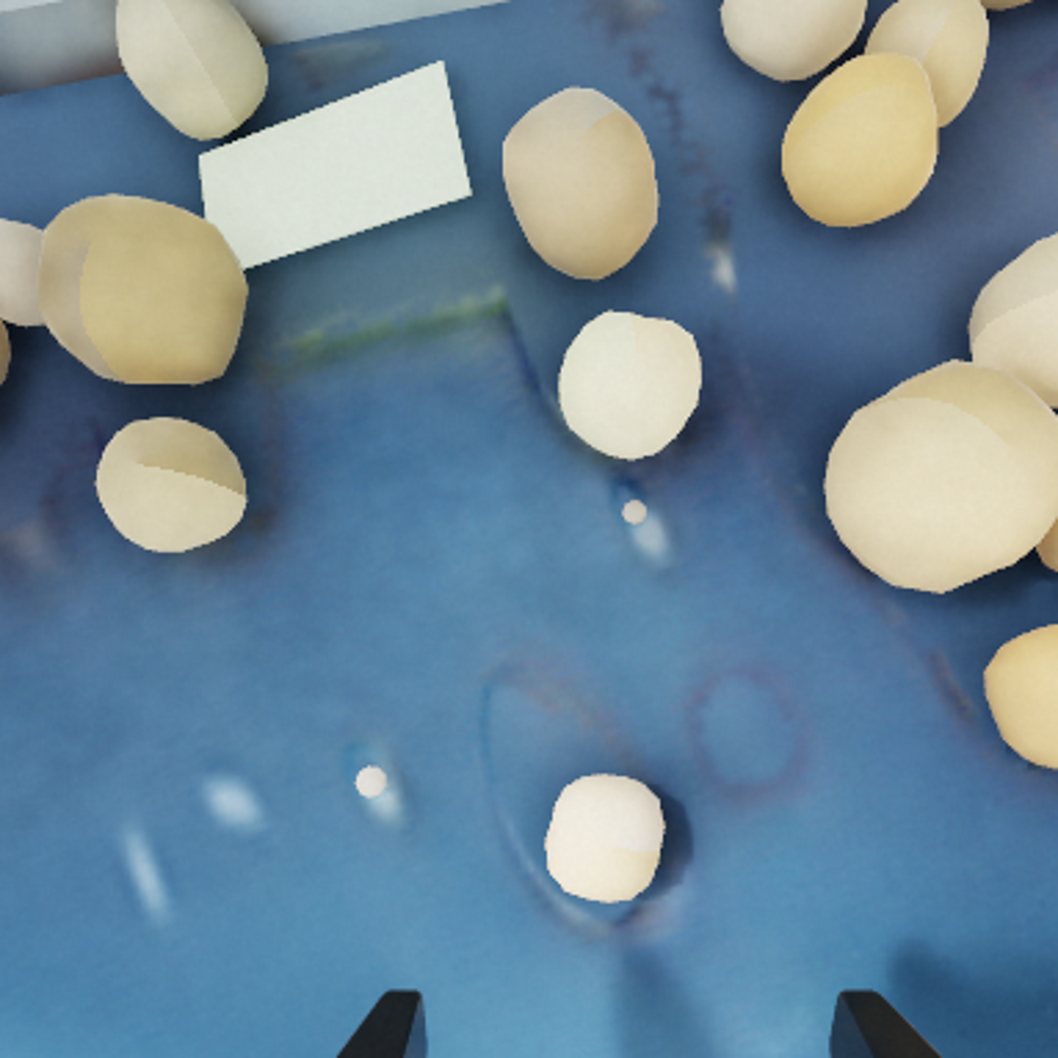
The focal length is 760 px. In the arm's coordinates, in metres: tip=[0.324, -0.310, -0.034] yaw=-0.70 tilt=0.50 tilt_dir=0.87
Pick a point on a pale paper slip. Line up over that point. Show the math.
Pale paper slip: at (343, 178)
Where the gripper would land: (602, 885)
Error right in the picture: about -0.056 m
Error up in the picture: about 0.145 m
Picture right, in the arm's axes = (cos(yaw), sin(yaw)) = (cos(-0.70), sin(-0.70)) = (0.765, -0.644)
Picture up, in the arm's axes = (-sin(yaw), cos(yaw)) = (0.644, 0.765)
Move = error right * picture right + error up * picture up = -0.056 * (0.765, -0.644) + 0.145 * (0.644, 0.765) = (0.051, 0.147) m
Goal = tip + move = (0.324, -0.310) + (0.051, 0.147) = (0.375, -0.163) m
Distance to move = sqrt(0.051^2 + 0.147^2) = 0.156 m
Lined up already (within 0.02 m)? 0.156 >= 0.02, so no
